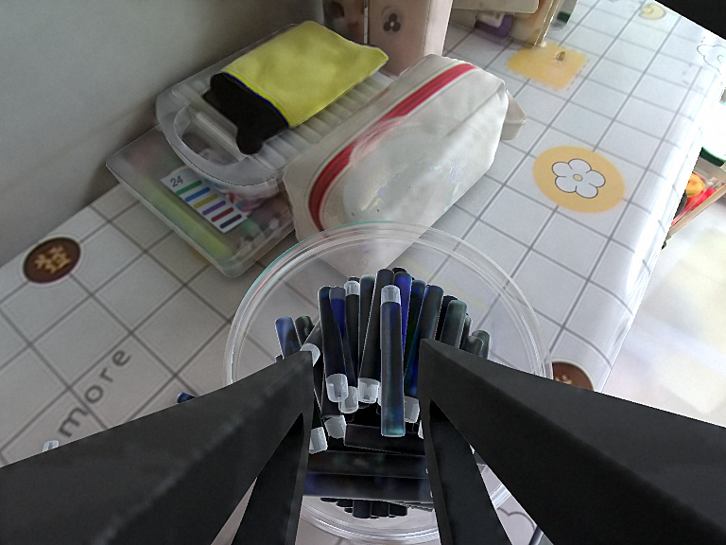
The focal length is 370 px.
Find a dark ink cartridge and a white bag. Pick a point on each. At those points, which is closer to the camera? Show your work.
Dark ink cartridge: pixel (388, 392), depth ≈ 11.7 cm
White bag: pixel (422, 147), depth ≈ 24.5 cm
Comparison: 11.7 < 24.5
Closer: dark ink cartridge
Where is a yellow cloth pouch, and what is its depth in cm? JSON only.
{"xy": [307, 59], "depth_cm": 30.2}
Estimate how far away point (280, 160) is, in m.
0.278
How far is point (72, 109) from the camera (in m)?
0.272
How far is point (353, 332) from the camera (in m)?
0.143
